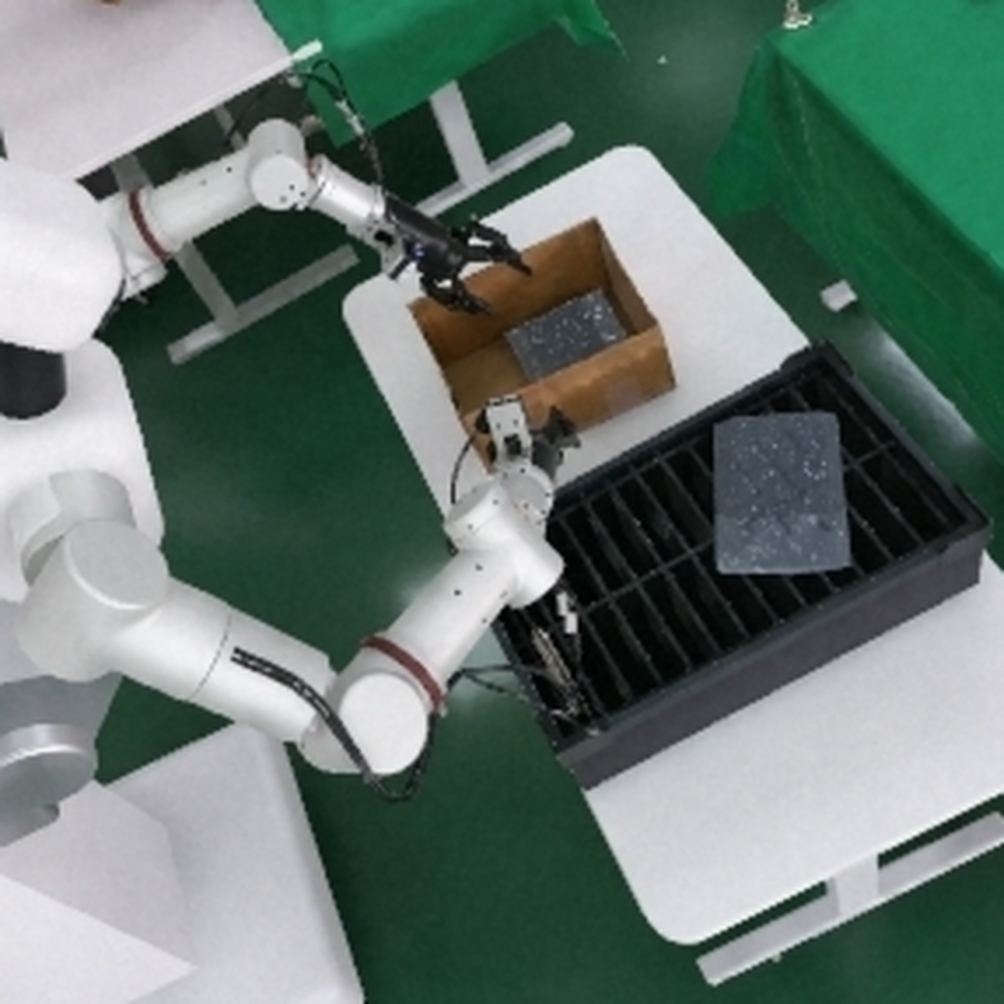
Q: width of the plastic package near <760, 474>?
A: Roughly 15 centimeters
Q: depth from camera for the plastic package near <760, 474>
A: Roughly 158 centimeters
